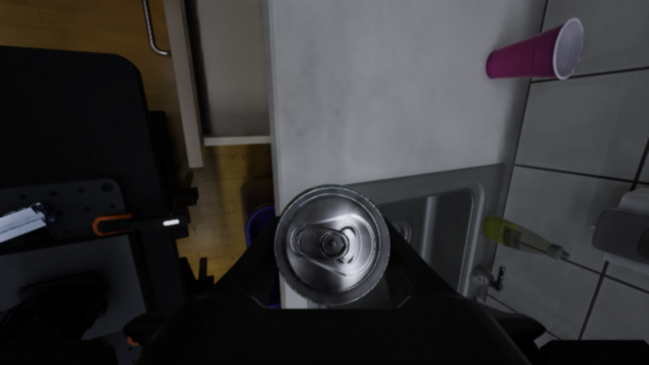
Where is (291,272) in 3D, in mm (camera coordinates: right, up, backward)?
(-16, -43, -109)

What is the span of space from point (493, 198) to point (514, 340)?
2.143 ft

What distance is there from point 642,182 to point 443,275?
0.445 meters

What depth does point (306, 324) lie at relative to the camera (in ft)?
0.084

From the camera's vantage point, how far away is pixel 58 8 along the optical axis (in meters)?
0.773

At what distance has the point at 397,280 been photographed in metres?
0.110

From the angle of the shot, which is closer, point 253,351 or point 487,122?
point 253,351

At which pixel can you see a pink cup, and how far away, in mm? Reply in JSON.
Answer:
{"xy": [559, 47], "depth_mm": 425}

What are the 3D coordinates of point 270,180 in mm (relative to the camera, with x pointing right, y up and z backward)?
(-271, 11, -1168)

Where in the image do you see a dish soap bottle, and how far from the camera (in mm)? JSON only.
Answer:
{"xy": [506, 234], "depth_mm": 557}

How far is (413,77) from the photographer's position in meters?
0.408

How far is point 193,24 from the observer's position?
1.273 feet

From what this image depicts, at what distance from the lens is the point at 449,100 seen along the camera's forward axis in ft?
1.507

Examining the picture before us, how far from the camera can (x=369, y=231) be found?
0.110 meters

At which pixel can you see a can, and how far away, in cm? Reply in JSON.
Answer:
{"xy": [349, 244], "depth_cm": 10.6}

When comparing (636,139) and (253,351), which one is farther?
(636,139)

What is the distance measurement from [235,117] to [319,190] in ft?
1.317

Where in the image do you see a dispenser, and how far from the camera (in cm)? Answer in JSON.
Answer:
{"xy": [631, 238], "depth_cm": 37.8}

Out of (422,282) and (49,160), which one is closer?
(422,282)

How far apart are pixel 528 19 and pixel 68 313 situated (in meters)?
0.910

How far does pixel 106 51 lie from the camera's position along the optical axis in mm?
845
